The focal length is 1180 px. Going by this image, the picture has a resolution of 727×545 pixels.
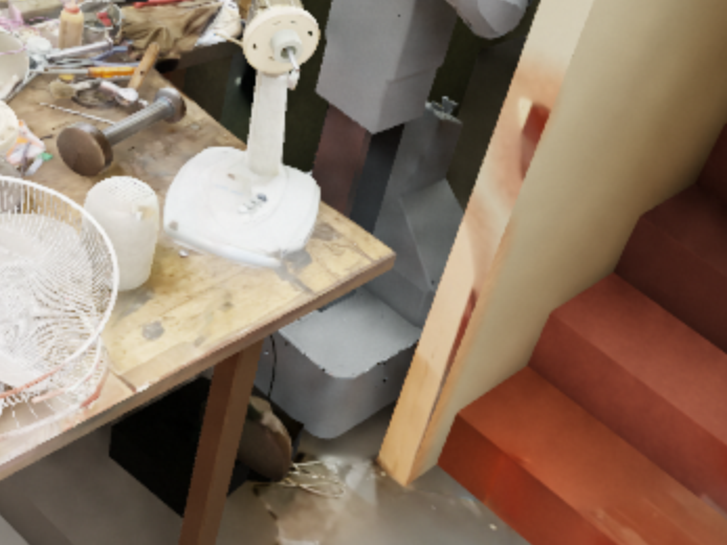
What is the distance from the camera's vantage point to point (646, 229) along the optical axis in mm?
2705

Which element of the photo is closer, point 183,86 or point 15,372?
point 15,372

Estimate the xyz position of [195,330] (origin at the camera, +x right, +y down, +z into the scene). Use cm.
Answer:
(-23.9, 8.4, 172.0)

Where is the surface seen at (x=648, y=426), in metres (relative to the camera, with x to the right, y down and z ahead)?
(0.628, 0.339, 2.550)

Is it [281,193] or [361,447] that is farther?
[361,447]

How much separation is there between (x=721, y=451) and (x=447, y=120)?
0.924 meters

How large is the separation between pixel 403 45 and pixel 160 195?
1.802ft

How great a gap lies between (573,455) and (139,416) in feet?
3.035

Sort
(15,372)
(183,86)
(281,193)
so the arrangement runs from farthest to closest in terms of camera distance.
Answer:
(183,86) → (281,193) → (15,372)

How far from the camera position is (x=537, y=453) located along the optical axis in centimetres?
251.5

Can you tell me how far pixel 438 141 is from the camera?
102.44 inches

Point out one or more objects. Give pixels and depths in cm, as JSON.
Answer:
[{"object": "brown rag cloth", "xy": [158, 28], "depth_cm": 224.4}]

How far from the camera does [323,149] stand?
8.002 feet

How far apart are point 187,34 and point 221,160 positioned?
42.2 cm

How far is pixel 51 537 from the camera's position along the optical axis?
235.2 centimetres

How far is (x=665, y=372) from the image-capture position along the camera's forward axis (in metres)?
2.562

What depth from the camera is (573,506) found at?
2.418 metres

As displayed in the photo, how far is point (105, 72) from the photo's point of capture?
2149mm
